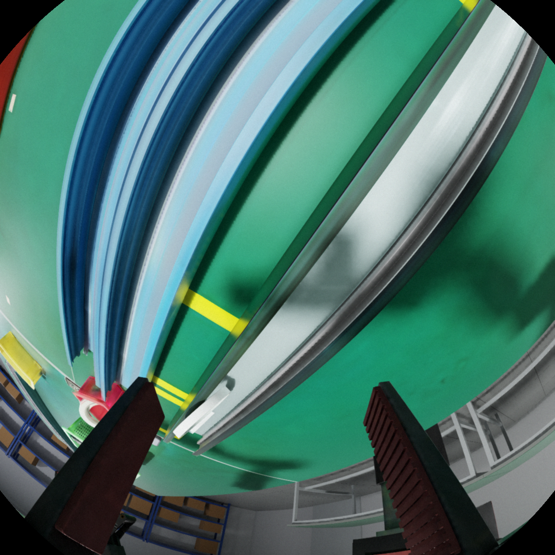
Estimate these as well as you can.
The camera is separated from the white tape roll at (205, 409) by 20 cm.
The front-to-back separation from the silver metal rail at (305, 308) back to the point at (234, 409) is 9 cm.
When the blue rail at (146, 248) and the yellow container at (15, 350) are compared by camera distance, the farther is the yellow container.
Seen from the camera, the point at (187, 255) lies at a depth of 14 cm.
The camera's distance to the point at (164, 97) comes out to 9 cm.
